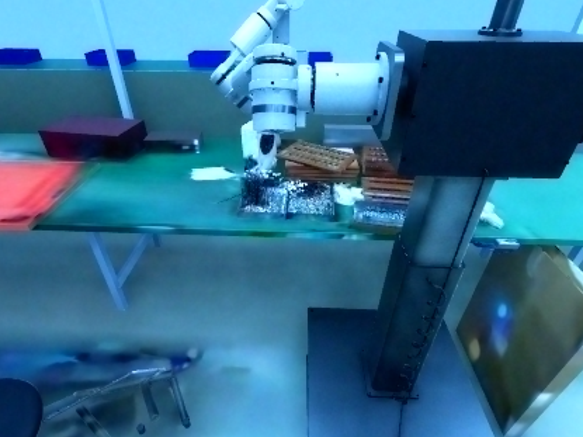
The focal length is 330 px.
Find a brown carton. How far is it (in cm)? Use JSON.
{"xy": [524, 301], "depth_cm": 117.2}
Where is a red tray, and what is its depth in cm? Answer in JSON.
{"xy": [18, 196], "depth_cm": 126.2}
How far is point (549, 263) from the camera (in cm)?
106.1
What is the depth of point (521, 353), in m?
1.179
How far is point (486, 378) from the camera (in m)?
1.386
